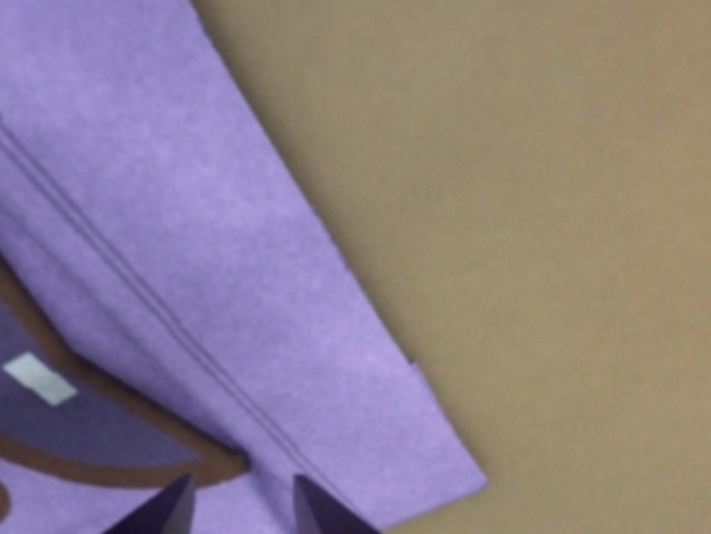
camera depth of the spot at <334, 272>	0.176 m.
deeper object, the spot at <596, 103> vs the spot at <692, 220>	The spot at <692, 220>.
depth reading for the spot at <76, 313>	0.167 m.
distance to the spot at <623, 120> minus distance to the spot at <351, 513>	0.061 m.
camera-to-spot at <241, 224> distance	0.159 m.
the spot at <623, 120> ↔ the spot at <76, 313> distance	0.179 m.
